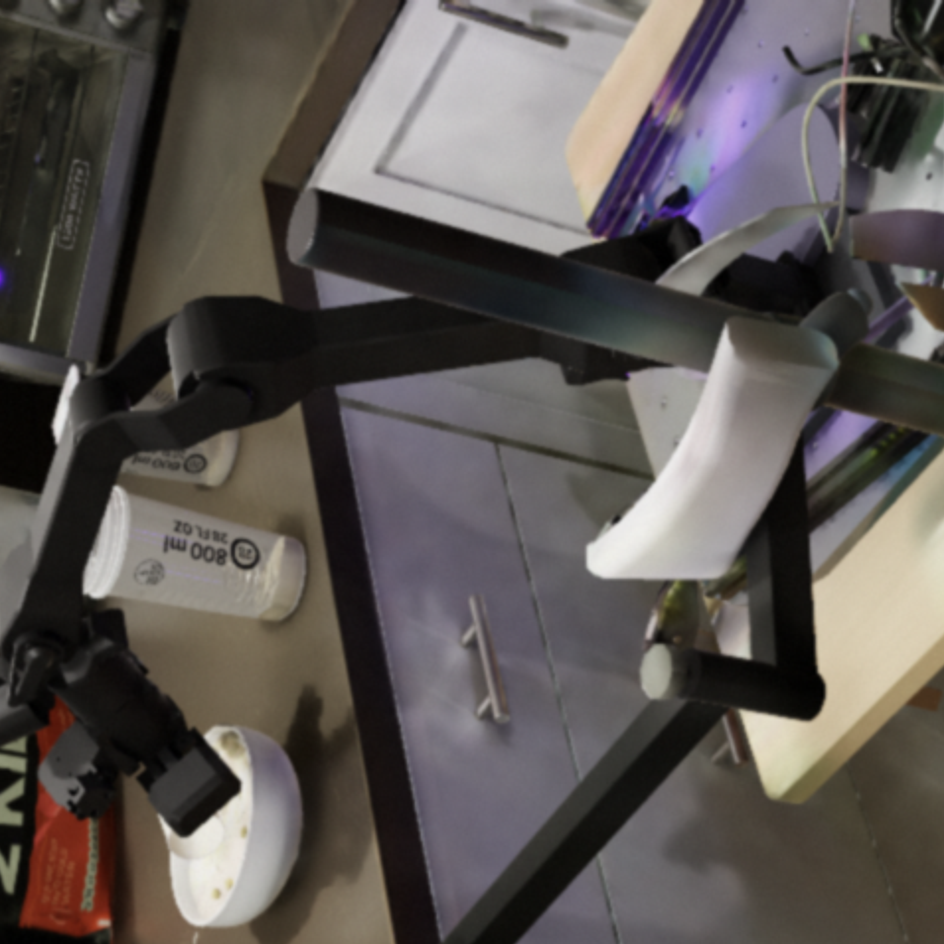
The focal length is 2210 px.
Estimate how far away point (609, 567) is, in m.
1.069
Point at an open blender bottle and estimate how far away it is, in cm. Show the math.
Location: (198, 575)
Opposite edges: (185, 608), (212, 517)
Span in the image = sqrt((212 - 185)**2 + (608 - 517)**2) = 95 px
True span ~ 7.8 cm
Distance = focal length * true span / span in the image = 2210 * 7.8 / 95 = 181.5 cm
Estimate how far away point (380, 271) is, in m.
1.003
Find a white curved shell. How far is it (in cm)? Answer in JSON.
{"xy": [751, 413], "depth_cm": 99.8}
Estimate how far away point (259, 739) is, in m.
1.752
